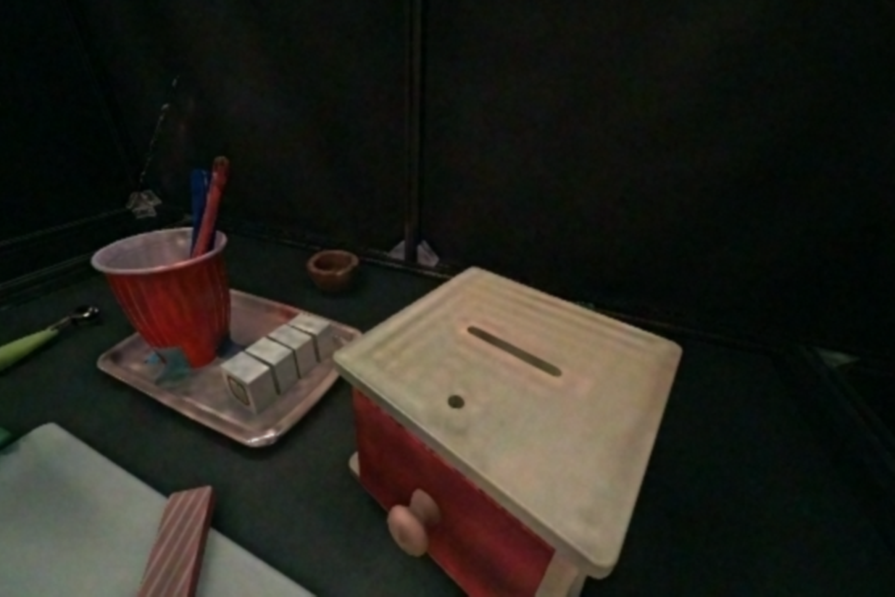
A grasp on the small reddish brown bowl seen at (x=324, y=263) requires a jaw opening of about 6 cm.
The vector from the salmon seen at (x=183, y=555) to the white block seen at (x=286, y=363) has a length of 13 cm.
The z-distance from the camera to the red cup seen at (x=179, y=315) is 29 cm.
